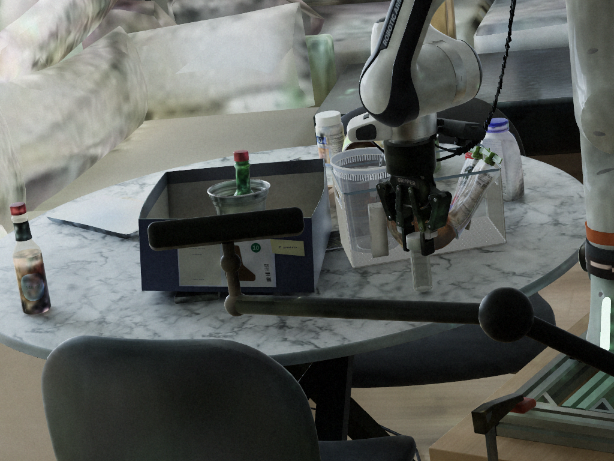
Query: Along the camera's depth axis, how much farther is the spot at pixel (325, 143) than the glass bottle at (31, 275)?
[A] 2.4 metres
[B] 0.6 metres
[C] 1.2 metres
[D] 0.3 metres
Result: B
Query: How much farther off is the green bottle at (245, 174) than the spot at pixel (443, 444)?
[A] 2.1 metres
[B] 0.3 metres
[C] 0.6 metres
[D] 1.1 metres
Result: C
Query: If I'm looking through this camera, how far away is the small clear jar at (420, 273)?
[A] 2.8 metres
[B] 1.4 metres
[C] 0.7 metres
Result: A
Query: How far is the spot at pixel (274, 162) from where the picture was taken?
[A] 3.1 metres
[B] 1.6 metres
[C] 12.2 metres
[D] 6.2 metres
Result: A
